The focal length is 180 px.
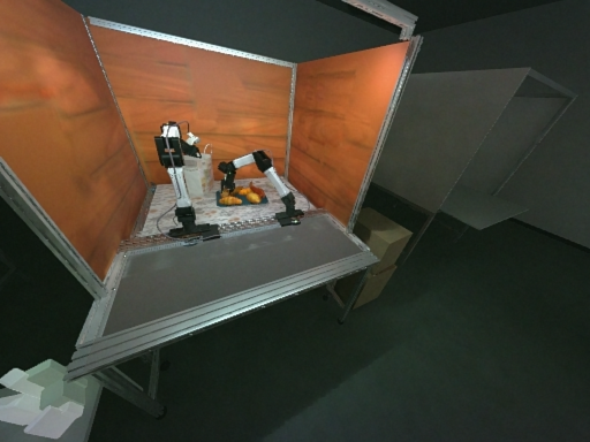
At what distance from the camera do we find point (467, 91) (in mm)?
1312

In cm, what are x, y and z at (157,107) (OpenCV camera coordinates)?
(-96.5, -79.5, 123.7)

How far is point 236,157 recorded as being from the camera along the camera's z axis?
64.76 inches

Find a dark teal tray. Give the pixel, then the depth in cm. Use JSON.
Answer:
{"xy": [239, 196], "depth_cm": 142.4}

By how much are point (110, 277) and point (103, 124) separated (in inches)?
31.23

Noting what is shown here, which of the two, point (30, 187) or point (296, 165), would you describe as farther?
point (296, 165)

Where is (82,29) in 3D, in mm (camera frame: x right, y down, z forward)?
(-1064, -960, 883)

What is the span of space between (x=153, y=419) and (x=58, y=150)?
1318 mm

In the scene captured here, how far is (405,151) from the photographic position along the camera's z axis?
1781 mm

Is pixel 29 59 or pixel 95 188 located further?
pixel 95 188

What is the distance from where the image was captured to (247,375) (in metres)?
1.102

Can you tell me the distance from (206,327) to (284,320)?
89.6 cm

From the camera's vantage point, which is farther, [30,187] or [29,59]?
[29,59]

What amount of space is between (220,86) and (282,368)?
2040mm

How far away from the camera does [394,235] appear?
1.224m

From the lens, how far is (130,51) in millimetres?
1056

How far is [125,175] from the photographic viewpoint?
106.7 cm

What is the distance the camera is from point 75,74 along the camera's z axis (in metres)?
0.763
